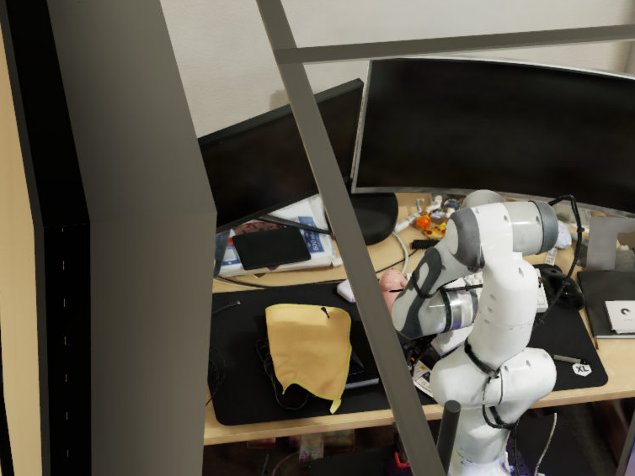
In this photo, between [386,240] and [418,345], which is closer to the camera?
[418,345]

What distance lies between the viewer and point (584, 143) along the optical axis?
14.287 ft

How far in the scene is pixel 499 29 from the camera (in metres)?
4.531

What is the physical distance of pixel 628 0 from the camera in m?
4.558

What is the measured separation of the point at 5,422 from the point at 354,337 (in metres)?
0.817

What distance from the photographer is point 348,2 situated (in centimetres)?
437.5

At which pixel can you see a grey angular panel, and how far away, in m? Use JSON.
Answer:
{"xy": [600, 237], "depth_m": 4.434}

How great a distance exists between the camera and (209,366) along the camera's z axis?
4.131 meters

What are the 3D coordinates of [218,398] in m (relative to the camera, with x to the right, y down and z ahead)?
(-0.218, 0.353, 4.063)

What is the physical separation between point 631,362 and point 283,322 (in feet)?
2.650

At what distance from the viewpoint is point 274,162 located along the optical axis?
4239mm

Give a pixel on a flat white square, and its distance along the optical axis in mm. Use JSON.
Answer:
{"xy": [627, 319], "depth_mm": 4310}

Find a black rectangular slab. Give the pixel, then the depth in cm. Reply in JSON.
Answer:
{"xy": [264, 243], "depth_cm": 436.7}

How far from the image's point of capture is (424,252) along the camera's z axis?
3900 mm

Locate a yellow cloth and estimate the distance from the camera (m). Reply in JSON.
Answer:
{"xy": [312, 363], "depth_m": 4.070}

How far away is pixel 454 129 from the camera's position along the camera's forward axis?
434.9 cm

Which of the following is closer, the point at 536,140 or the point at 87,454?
the point at 87,454

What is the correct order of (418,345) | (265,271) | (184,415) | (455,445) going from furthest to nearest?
(265,271) → (418,345) → (455,445) → (184,415)

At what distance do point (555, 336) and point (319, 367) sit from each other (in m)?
0.591

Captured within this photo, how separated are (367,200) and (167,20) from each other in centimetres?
65.8

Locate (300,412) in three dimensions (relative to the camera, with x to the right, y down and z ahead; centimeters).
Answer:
(-3.8, 38.3, 405.1)
